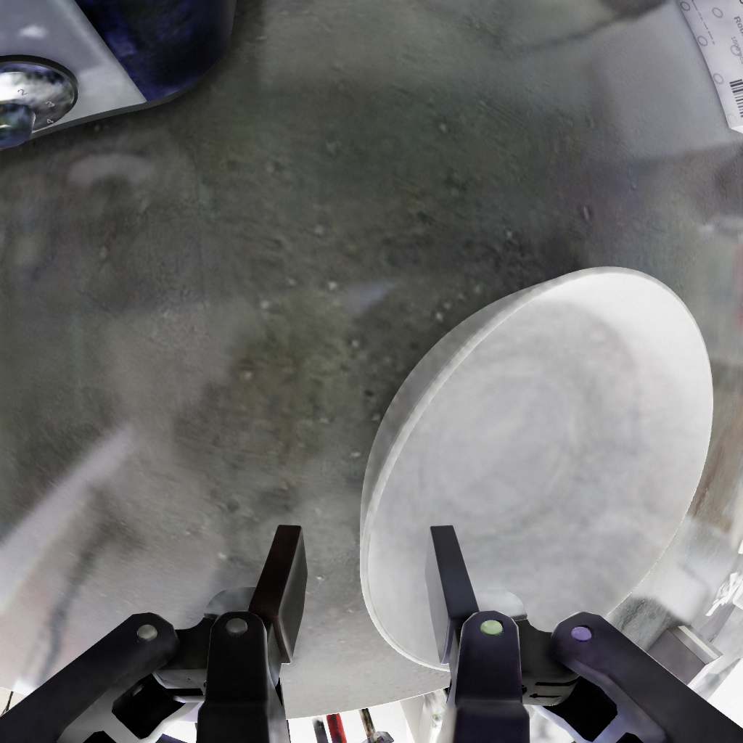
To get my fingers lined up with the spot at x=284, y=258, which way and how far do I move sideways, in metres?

0.032 metres left

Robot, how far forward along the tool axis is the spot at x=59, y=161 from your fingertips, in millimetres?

~29 millimetres

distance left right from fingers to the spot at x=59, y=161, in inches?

5.2 inches left

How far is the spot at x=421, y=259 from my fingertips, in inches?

~4.4 inches

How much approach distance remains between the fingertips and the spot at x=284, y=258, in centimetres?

~5.0 centimetres

